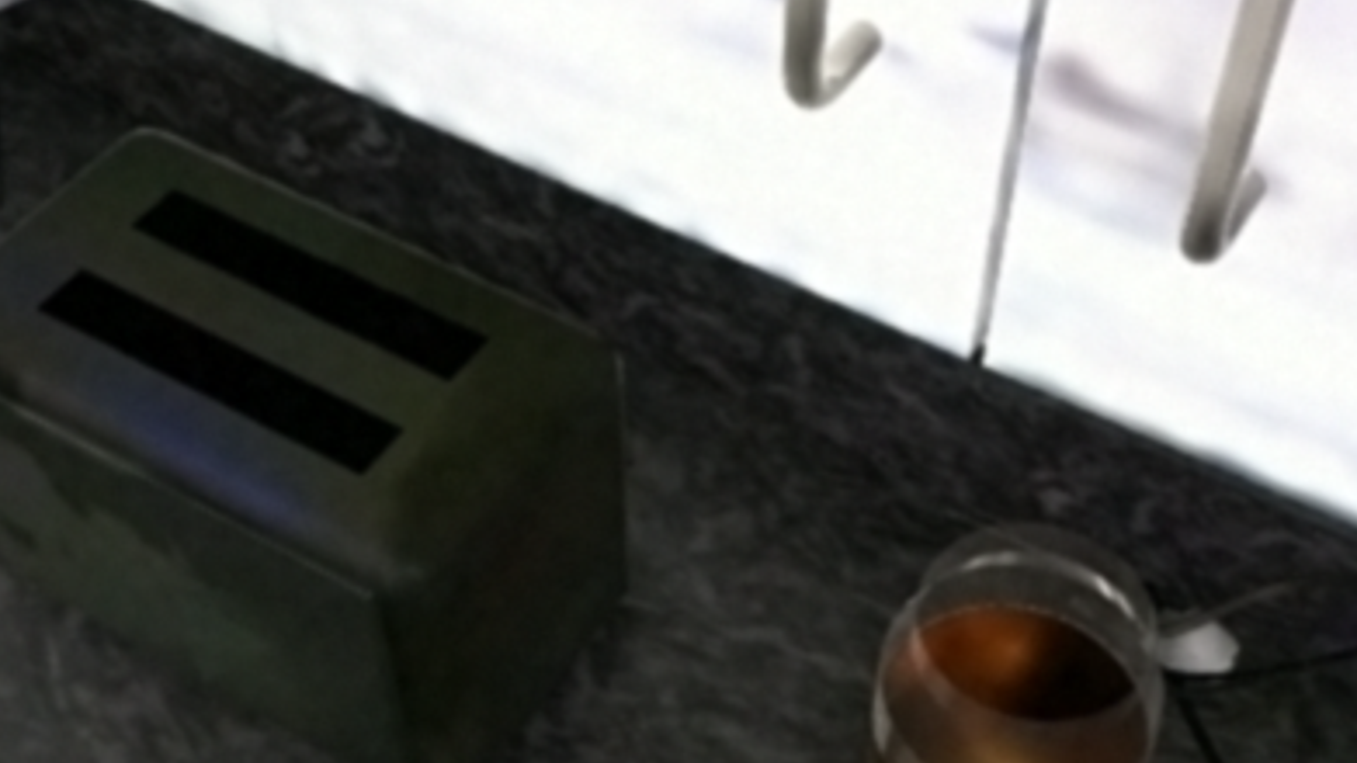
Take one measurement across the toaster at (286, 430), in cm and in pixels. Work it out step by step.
Physical size ~ 22.2 cm
Endpoints: (157, 655), (396, 239)
Size in pixels = sqrt((396 - 157)**2 + (655 - 239)**2) = 480 px
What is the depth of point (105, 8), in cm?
109.8
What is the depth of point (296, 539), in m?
0.76
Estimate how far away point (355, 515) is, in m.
0.76
